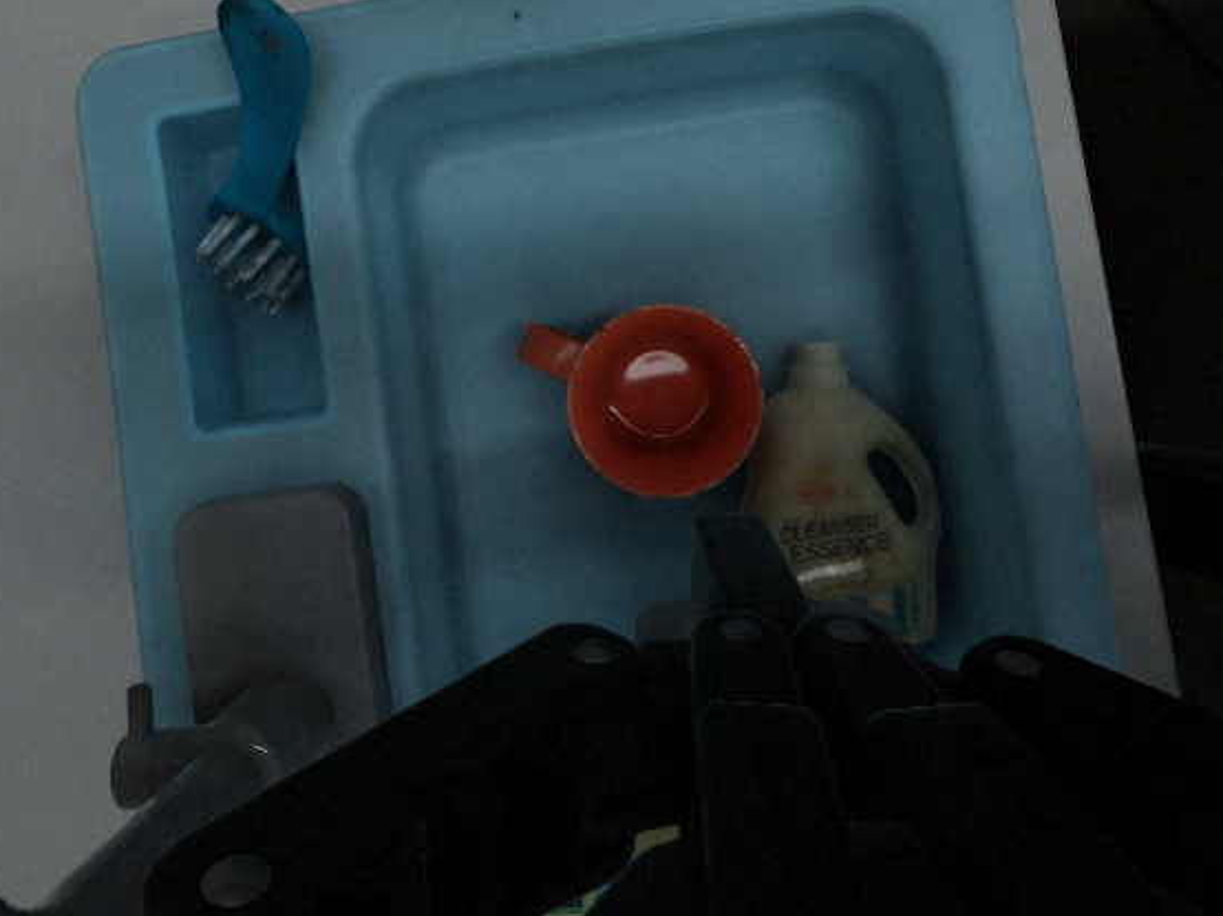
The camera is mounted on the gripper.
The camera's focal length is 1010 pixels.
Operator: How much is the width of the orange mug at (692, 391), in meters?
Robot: About 0.058 meters.
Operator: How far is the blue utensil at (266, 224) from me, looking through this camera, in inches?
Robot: Estimated at 11.2 inches.
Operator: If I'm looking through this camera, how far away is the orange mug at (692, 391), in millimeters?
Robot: Depth: 335 millimeters.
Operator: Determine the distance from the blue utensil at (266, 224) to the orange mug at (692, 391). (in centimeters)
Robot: 14.6 centimeters or so.
